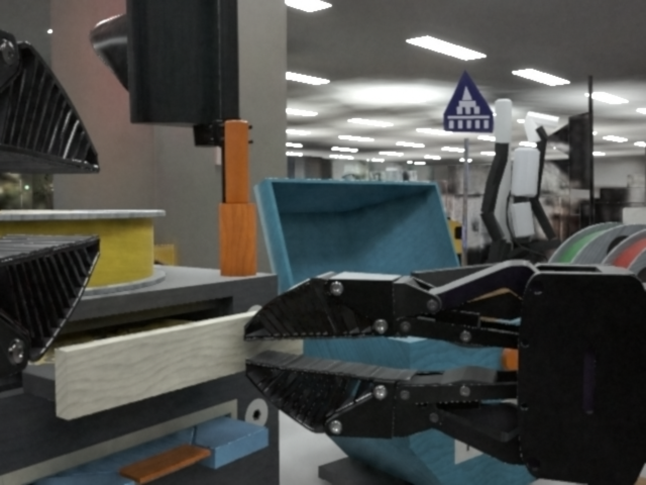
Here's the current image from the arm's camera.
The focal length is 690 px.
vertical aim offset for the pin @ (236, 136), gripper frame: 3.9 centimetres up
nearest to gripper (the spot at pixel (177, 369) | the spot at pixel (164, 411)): The spot at pixel (177, 369)
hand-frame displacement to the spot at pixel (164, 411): 2.2 centimetres to the left, 10.9 centimetres down, 16.2 centimetres forward
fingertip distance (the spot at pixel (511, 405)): 19.9 centimetres
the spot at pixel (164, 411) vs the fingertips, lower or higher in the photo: Lower
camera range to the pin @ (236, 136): 41.7 centimetres
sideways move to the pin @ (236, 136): 0.3 centimetres to the right
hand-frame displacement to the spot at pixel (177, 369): 0.3 centimetres to the right, 7.2 centimetres down, 10.3 centimetres forward
